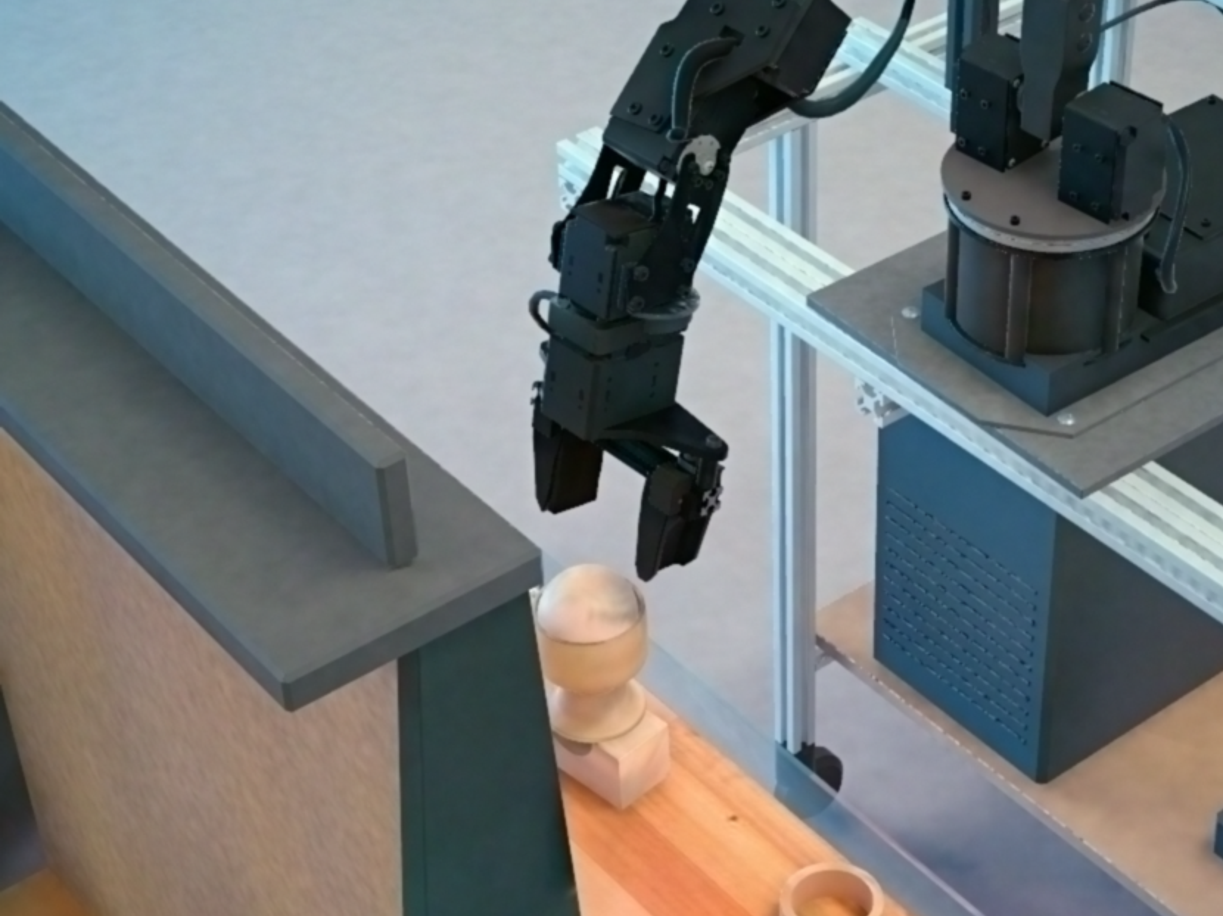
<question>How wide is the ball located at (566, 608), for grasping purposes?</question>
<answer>Probably around 39 mm.</answer>
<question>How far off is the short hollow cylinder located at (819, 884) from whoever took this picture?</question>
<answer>Depth: 1025 mm.</answer>
